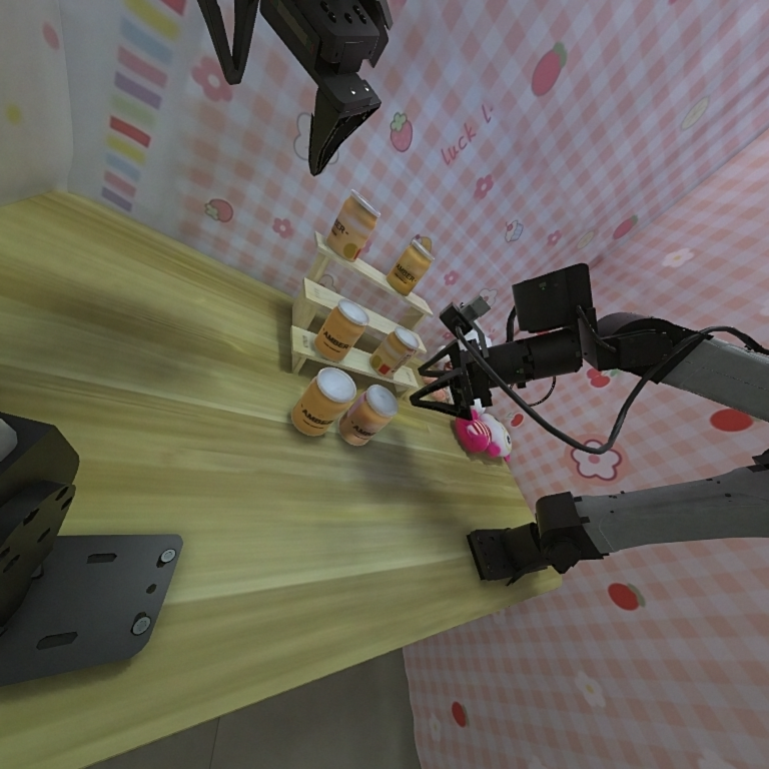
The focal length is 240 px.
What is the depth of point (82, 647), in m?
0.14
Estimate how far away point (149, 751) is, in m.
0.51
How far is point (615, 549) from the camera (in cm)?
32.7
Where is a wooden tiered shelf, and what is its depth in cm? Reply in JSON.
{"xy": [303, 306], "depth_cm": 46.3}
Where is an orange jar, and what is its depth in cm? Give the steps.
Location: (386, 365)
Edge pixels: (375, 371), (411, 332)
Size in the image = sqrt((411 - 375)^2 + (371 - 332)^2) = 53 px
Real size: about 11.0 cm
Distance = focal length * real size / size in the image = 240 * 11.0 / 53 = 49.8 cm
